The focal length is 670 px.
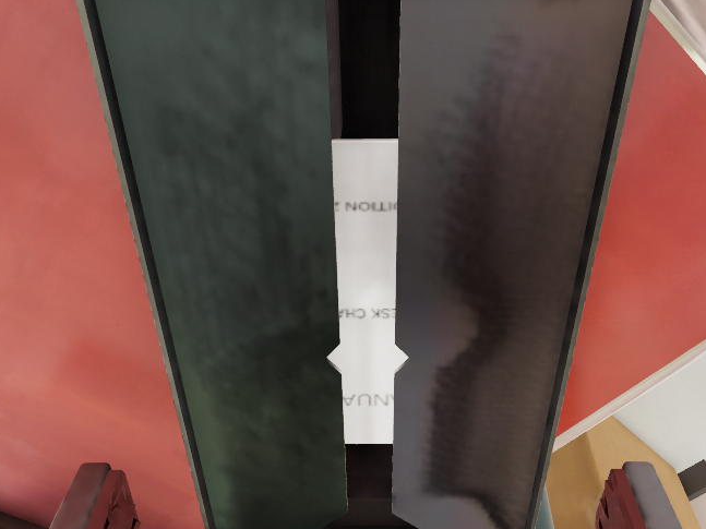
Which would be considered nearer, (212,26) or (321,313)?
(212,26)

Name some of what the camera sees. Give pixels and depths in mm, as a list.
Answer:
- black cardboard box (493,338): 161 mm

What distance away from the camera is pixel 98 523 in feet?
0.363

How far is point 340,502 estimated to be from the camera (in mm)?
198

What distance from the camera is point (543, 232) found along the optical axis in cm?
14.4

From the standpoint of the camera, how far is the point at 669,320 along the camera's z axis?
24.3cm

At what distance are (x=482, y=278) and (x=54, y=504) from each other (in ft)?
0.850

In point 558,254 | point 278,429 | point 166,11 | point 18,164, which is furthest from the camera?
point 18,164

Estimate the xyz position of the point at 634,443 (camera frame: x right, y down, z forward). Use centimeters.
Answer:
(57.1, 36.3, 132.9)

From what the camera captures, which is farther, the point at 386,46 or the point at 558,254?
the point at 386,46

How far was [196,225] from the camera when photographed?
147 mm

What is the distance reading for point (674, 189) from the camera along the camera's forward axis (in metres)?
0.214

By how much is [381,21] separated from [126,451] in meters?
0.212

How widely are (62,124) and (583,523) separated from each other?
1080 millimetres

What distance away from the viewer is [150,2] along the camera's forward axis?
12.1 centimetres

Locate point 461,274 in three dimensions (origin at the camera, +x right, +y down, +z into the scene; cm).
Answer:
(2.5, 0.2, 15.1)

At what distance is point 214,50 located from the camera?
0.125 meters

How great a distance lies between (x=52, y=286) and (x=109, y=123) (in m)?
0.132
